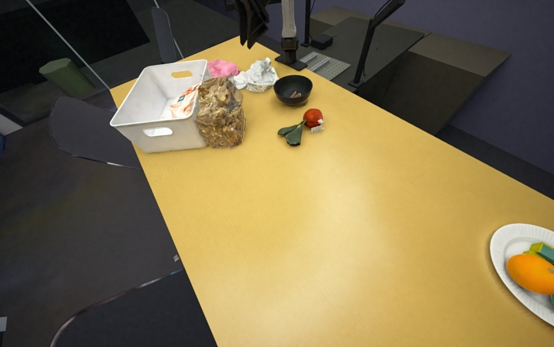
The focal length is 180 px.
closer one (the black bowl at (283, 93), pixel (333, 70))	The black bowl at (283, 93).
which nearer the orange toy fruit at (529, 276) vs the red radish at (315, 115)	The orange toy fruit.
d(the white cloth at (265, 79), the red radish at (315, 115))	36.3 centimeters.
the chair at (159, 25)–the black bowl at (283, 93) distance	132.6 centimeters.
